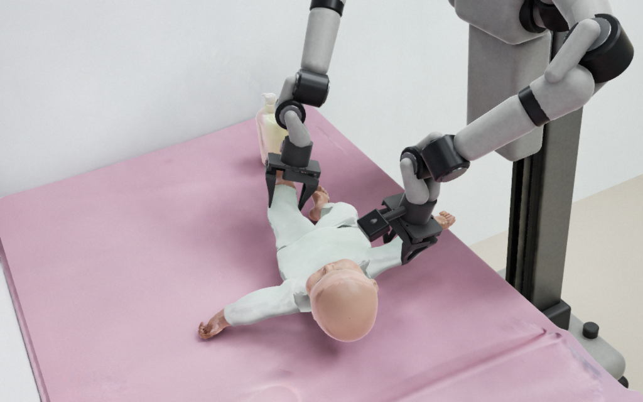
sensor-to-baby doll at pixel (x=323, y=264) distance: 143cm
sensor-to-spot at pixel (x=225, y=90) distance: 204cm
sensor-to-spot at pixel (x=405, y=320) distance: 146cm
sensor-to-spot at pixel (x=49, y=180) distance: 194cm
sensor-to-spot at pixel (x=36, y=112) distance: 185cm
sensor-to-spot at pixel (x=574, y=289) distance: 255cm
